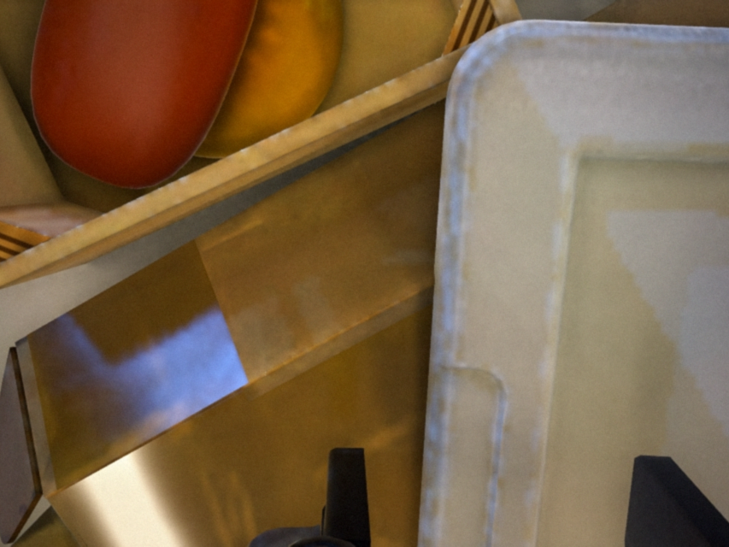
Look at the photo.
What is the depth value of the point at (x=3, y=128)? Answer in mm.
About 225 millimeters.
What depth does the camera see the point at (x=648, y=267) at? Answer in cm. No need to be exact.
I'd say 18 centimeters.
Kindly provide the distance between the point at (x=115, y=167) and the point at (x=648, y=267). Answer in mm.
Roughly 130 millimeters.
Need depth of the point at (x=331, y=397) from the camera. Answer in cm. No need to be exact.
Roughly 19 centimeters from the viewpoint.
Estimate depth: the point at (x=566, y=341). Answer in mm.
The depth is 184 millimeters.
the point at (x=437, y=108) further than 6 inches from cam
Yep
